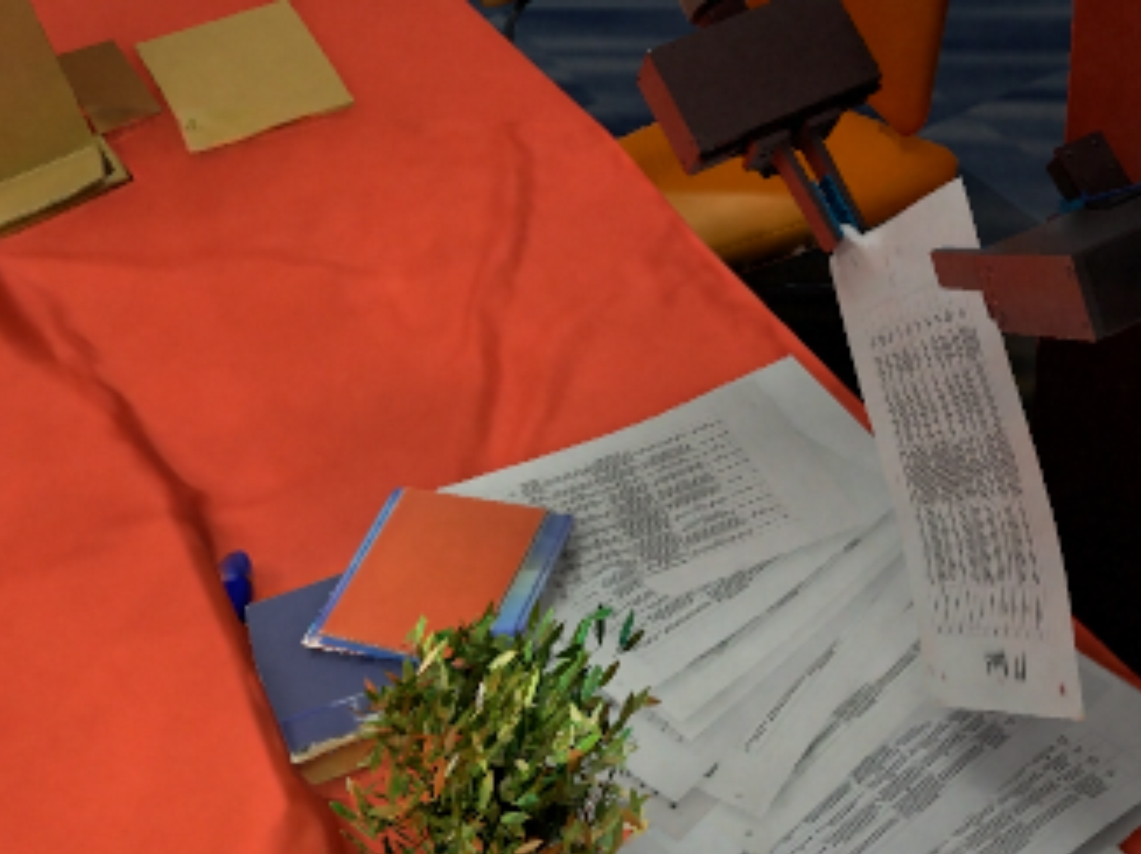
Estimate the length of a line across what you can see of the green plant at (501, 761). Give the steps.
Actual span ≈ 19.2 cm
Opposite edges: (364, 722), (643, 802)
Span in the image = √((643 - 364)² + (802 - 722)²) = 290 px
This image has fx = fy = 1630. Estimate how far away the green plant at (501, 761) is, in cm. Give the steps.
Distance = focal length · actual span / span in the image = 1630 · 19.2 / 290 = 107.9 cm
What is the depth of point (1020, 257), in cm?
79.6
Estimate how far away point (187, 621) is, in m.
1.415
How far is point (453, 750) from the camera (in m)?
1.062
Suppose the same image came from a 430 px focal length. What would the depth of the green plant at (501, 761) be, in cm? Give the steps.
Distance = focal length · actual span / span in the image = 430 · 19.2 / 290 = 28.5 cm
